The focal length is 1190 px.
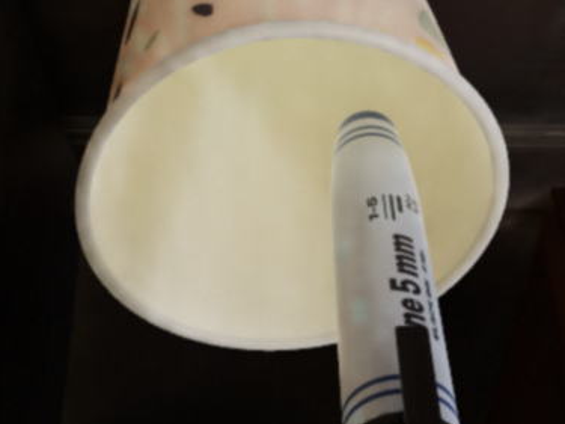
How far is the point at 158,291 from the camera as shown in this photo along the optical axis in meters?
0.27

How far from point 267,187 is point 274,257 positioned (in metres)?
0.02

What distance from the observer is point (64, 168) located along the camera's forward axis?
1.149 feet

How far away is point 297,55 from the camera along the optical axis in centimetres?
32.7

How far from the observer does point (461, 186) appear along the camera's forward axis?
25.8 centimetres

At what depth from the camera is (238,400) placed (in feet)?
1.49

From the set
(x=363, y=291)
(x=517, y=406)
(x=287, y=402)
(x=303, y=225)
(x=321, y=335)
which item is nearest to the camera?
(x=363, y=291)

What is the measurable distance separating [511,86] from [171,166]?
12.4 centimetres

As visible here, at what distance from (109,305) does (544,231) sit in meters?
0.15

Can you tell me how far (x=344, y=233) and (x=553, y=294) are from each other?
185 mm

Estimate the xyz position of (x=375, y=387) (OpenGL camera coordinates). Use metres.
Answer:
(0.014, -0.027, -0.181)

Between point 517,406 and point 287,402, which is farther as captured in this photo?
point 287,402

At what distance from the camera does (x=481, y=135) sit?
0.780 ft

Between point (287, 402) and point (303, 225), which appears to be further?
point (287, 402)

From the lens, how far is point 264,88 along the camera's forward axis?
32.0 centimetres

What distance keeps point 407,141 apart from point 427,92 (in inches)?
0.49

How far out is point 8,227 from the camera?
0.29m

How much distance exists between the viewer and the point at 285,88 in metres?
0.32

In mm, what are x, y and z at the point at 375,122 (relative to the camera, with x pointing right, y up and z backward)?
(19, 18, -239)

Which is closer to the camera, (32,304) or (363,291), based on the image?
(363,291)

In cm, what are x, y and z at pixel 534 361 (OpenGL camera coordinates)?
(8.4, -5.0, -40.3)

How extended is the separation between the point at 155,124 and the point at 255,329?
0.191ft

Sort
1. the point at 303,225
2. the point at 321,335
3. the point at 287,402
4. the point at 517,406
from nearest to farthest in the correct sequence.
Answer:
1. the point at 321,335
2. the point at 303,225
3. the point at 517,406
4. the point at 287,402
